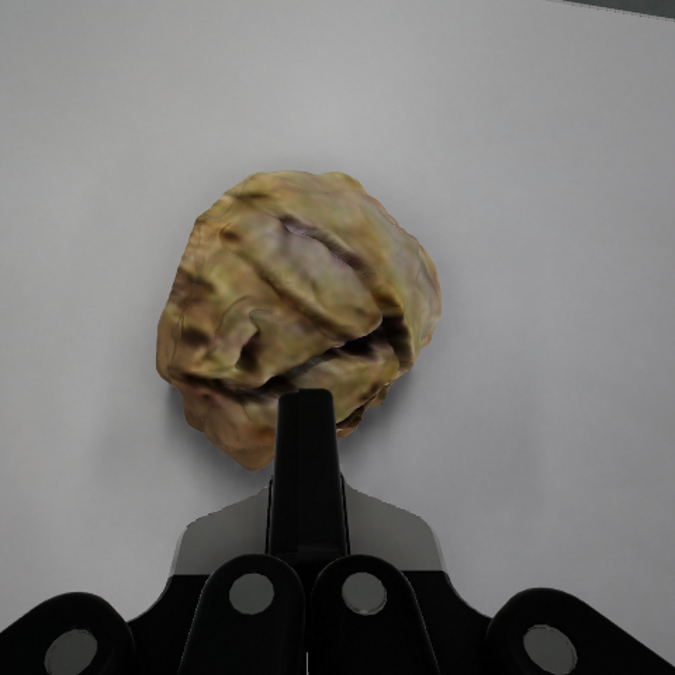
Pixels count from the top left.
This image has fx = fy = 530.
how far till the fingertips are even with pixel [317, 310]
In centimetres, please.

2.6

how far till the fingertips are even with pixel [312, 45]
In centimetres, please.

13.6

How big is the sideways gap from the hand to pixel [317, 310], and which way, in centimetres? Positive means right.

+0.3

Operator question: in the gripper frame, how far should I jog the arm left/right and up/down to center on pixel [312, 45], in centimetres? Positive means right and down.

+0.3, -6.1

